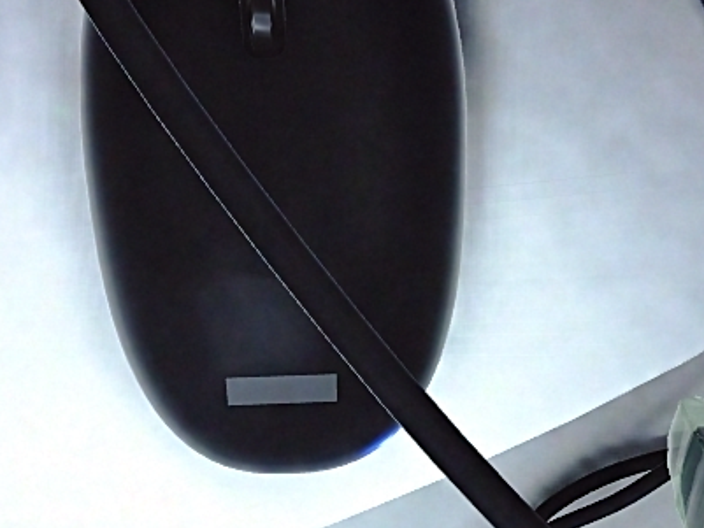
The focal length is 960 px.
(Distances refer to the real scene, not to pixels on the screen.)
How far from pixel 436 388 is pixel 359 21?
85 millimetres

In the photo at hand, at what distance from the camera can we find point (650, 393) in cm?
25.8

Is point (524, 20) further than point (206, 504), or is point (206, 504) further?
point (206, 504)

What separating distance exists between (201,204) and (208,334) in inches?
0.82

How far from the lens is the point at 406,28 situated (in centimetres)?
13.7

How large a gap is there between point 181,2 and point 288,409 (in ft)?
0.21

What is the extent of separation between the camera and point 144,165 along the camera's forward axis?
138 mm

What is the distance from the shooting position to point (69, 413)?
0.19 m

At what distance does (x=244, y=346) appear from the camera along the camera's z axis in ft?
0.48

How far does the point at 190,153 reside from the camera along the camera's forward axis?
0.324ft

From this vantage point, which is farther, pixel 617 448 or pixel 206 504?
pixel 617 448

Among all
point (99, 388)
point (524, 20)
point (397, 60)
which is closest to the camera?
point (397, 60)

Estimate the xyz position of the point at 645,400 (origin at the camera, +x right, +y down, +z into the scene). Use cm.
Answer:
(7.8, 3.7, 25.9)

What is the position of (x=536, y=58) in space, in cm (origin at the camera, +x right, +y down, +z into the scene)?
(3.2, -3.5, 16.5)

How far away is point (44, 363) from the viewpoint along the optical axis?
186 mm

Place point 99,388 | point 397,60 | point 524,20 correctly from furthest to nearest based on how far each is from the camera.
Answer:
point 99,388, point 524,20, point 397,60

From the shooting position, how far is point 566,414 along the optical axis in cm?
19.7

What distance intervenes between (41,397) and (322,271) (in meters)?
0.11

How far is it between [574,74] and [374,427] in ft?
0.23

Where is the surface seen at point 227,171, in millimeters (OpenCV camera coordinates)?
(-13, -10, 98)

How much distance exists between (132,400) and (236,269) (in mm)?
63

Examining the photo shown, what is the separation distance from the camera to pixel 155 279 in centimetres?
14.4

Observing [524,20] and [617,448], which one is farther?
[617,448]
